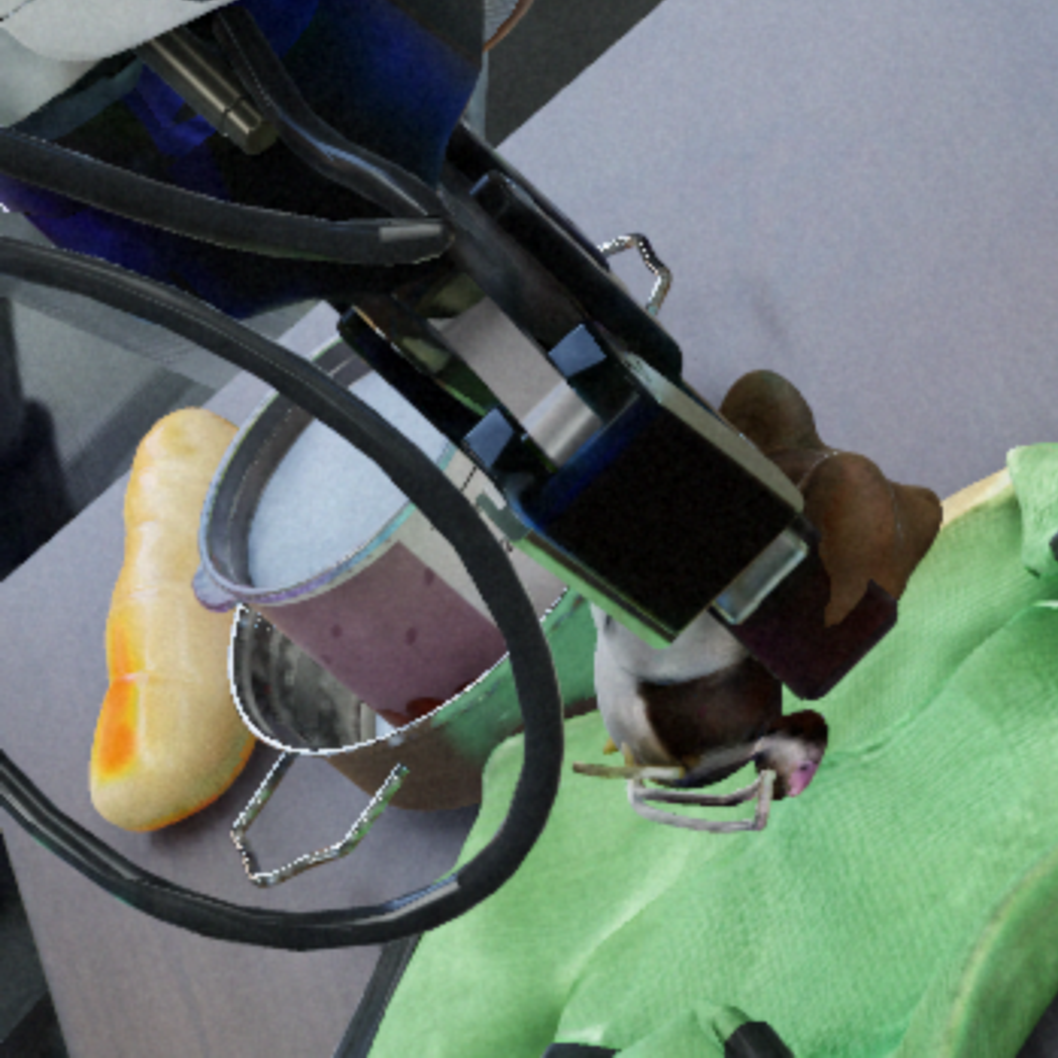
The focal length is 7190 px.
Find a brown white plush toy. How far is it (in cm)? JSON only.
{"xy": [662, 701], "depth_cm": 113.9}
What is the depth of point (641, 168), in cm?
141.8
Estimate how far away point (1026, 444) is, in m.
1.277
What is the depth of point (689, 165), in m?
1.407
